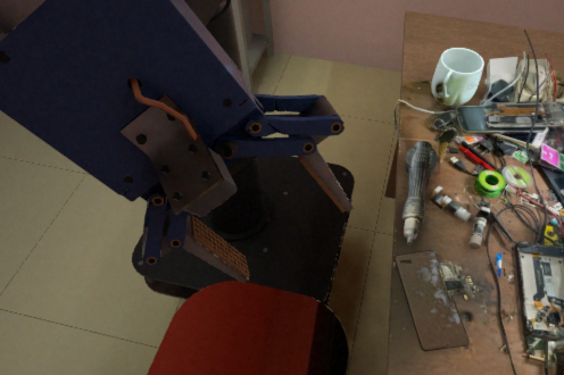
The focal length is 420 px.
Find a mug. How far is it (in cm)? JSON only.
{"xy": [458, 68], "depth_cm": 90.6}
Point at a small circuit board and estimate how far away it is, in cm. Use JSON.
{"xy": [462, 284], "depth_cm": 66.1}
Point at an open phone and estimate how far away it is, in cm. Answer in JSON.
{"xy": [523, 113], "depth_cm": 82.9}
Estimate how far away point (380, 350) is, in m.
1.35
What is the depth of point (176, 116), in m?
0.18
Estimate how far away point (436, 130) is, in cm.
84.5
